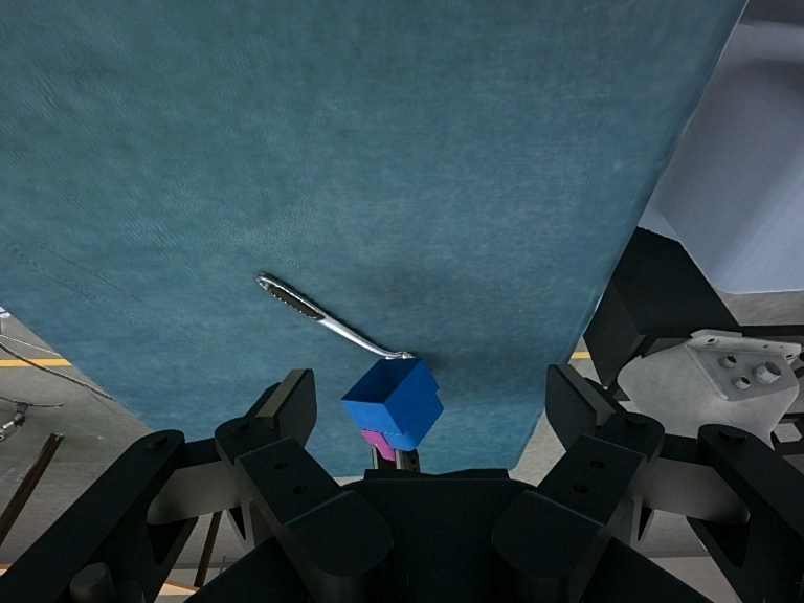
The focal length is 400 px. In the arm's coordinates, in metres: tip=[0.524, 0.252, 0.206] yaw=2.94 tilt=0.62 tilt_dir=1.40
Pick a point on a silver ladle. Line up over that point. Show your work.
Silver ladle: pixel (277, 293)
Where the gripper would land: (412, 113)
Error right in the picture ≈ -0.156 m
Error up in the picture ≈ -0.186 m
Picture right, in the arm's axes = (cos(yaw), sin(yaw)) = (cos(2.94), sin(2.94)) = (-0.980, 0.200)
Picture up, in the arm's axes = (-sin(yaw), cos(yaw)) = (-0.200, -0.980)
Move = error right × picture right + error up × picture up = -0.156 × (-0.980, 0.200) + (-0.186) × (-0.200, -0.980) = (0.190, 0.151) m
New position = tip + move = (0.524, 0.252) + (0.190, 0.151) = (0.714, 0.403) m
Distance to move = √(0.190² + 0.151²) = 0.243 m
Already lined up (within 0.02 m)? 0.243 ≥ 0.02, so no
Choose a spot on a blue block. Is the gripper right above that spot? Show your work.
Blue block: pixel (395, 393)
Where the gripper would land: (412, 113)
Error right in the picture ≈ -0.023 m
Error up in the picture ≈ -0.170 m
Picture right, in the arm's axes = (cos(yaw), sin(yaw)) = (cos(2.94), sin(2.94)) = (-0.980, 0.200)
Picture up, in the arm's axes = (-sin(yaw), cos(yaw)) = (-0.200, -0.980)
Move = error right × picture right + error up × picture up = -0.023 × (-0.980, 0.200) + (-0.170) × (-0.200, -0.980) = (0.057, 0.162) m
New position = tip + move = (0.524, 0.252) + (0.057, 0.162) = (0.581, 0.414) m
Distance to move = √(0.057² + 0.162²) = 0.172 m
Lined up (within 0.02 m)? 0.172 ≥ 0.02, so no
